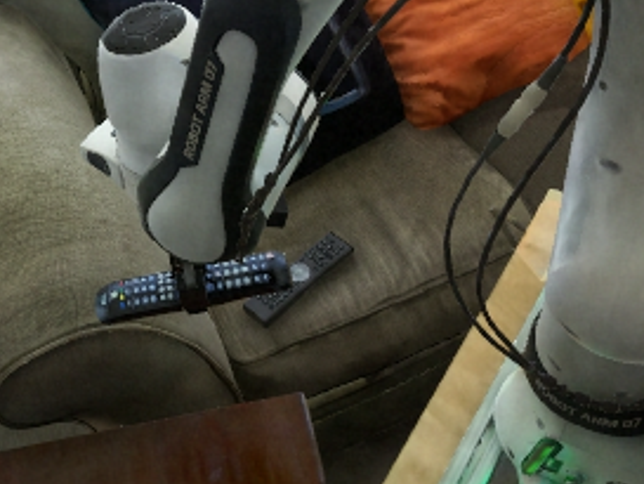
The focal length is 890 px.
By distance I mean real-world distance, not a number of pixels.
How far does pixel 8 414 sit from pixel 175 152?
59.9 cm

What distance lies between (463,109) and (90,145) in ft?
2.886

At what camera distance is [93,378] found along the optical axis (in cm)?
109.6

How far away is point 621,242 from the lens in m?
0.515

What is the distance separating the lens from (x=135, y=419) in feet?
4.039

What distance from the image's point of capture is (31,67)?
1.322 metres

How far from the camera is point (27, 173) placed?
1.150 m

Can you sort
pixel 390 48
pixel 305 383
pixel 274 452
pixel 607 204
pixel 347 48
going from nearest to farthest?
1. pixel 607 204
2. pixel 274 452
3. pixel 305 383
4. pixel 347 48
5. pixel 390 48

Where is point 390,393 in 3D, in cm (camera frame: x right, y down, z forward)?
(11.3, 25.0, 148.6)

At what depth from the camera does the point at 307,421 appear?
1077 mm

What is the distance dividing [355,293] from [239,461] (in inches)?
15.24

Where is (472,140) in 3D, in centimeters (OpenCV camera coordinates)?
(25.9, -17.4, 153.5)

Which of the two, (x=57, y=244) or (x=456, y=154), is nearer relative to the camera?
(x=57, y=244)

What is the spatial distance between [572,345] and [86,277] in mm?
599

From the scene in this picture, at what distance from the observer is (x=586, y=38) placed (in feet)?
5.317

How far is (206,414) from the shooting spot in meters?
1.082

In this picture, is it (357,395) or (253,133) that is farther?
(357,395)

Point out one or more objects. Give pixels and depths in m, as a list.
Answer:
- black remote (145, 298): 0.932 m
